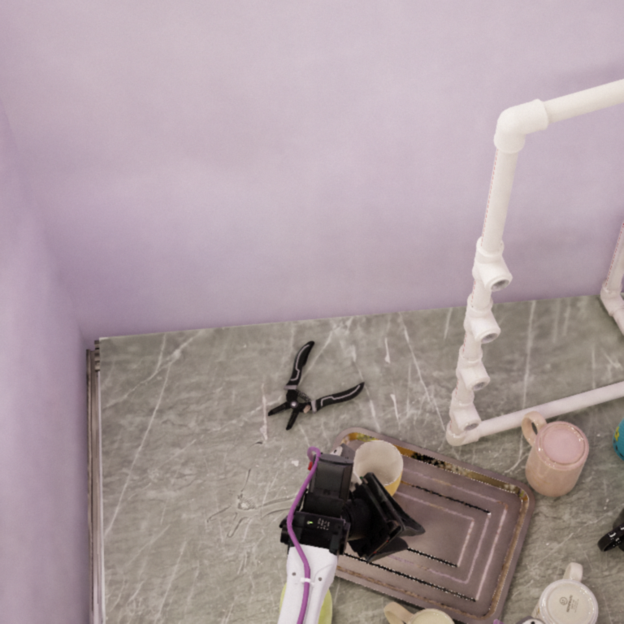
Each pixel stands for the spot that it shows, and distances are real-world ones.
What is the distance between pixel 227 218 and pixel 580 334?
2.255ft

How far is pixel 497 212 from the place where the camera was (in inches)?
62.58

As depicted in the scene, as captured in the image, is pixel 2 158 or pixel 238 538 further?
pixel 238 538

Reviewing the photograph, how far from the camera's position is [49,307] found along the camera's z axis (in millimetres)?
2054

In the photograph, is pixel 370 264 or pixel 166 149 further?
pixel 370 264

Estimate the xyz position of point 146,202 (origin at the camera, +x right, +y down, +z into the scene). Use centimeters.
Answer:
(-25.2, -16.6, 201.4)

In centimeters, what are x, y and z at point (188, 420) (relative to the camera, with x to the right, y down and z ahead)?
(-21.0, 18.5, 225.1)

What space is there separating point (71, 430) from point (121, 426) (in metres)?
0.106

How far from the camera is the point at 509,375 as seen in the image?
2.294 m

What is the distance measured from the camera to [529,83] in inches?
72.63

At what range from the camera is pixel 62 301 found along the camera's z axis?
2166 millimetres

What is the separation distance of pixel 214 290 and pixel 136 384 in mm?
215

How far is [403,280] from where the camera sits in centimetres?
227.9

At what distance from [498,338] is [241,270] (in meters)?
0.478

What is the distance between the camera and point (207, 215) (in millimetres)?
2058

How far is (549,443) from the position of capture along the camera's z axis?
210.6cm

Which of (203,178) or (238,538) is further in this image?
(238,538)
